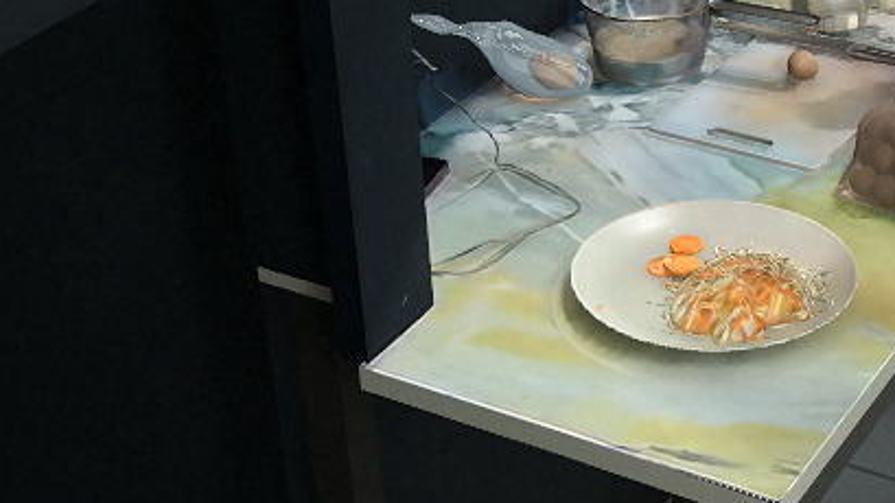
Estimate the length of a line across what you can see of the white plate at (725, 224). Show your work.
True size ≈ 25.6 cm
Edges: (571, 275), (857, 275)
Size in pixels = 857 − 571 = 286 px
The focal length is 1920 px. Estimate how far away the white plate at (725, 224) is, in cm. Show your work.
Distance = focal length × true size / size in pixels = 1920 × 25.6 / 286 = 171.9 cm
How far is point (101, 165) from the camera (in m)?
1.630
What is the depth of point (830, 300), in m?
1.697
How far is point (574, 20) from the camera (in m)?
2.277
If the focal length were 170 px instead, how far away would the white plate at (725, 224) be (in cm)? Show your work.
Distance = focal length × true size / size in pixels = 170 × 25.6 / 286 = 15.2 cm
